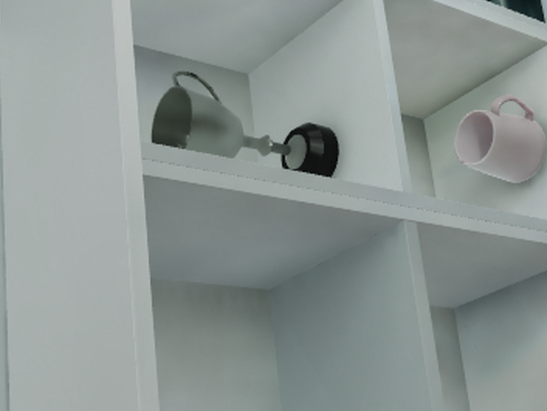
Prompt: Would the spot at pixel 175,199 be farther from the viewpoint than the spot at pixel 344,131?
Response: nope

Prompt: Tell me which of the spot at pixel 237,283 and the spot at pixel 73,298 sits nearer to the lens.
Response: the spot at pixel 73,298

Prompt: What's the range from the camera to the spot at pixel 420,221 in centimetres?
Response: about 109.0 cm

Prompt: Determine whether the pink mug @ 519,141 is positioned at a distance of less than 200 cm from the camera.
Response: yep

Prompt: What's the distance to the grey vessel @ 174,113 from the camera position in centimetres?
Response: about 114.8 cm

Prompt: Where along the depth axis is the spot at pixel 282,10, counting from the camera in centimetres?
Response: about 123.1 cm

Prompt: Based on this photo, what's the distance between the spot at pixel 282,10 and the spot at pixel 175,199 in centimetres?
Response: about 35.9 cm

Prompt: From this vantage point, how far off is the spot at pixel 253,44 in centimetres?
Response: about 129.7 cm

